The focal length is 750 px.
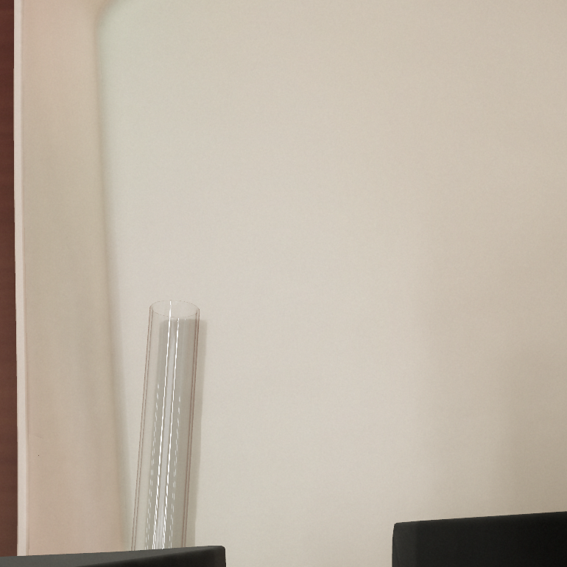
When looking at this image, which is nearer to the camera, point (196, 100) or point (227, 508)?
point (227, 508)

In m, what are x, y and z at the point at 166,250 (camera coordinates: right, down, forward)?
(-0.030, -0.008, 0.192)

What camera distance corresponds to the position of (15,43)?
0.565 feet

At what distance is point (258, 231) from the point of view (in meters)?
0.191

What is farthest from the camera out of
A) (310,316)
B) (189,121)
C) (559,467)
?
(189,121)

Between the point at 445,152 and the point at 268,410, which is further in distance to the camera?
the point at 445,152

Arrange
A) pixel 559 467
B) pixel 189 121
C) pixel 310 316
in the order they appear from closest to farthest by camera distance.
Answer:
pixel 559 467 < pixel 310 316 < pixel 189 121

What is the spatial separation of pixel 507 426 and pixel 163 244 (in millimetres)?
94

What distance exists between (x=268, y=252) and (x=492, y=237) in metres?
0.055

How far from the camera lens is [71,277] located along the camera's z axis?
0.168 meters

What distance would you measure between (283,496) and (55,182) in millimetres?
88

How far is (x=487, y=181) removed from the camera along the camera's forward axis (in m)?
0.189

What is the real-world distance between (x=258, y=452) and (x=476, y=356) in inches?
2.13

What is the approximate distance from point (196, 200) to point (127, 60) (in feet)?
0.172

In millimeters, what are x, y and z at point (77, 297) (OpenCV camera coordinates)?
(-46, 3, 169)

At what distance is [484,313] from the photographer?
176 millimetres

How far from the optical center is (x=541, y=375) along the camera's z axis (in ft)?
0.552

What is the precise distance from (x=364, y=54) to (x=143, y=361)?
0.338 feet

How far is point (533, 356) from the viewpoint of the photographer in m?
0.170

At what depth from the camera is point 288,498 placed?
16.4cm

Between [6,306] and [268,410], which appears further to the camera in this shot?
[6,306]

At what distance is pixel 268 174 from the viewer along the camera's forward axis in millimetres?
198

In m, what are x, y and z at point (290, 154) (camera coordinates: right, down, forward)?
(0.002, -0.034, 0.199)
